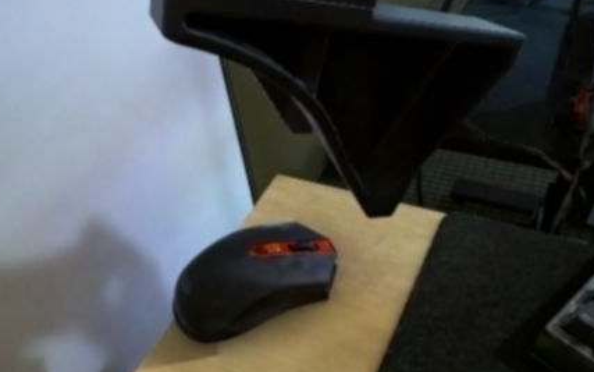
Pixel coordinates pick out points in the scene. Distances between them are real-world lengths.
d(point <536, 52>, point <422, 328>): 0.430 m.
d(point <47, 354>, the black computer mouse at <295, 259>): 0.520 m.
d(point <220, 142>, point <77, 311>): 0.415 m.
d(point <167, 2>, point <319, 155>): 1.362 m.
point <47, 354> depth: 0.609 m.
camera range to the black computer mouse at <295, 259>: 0.284 m.
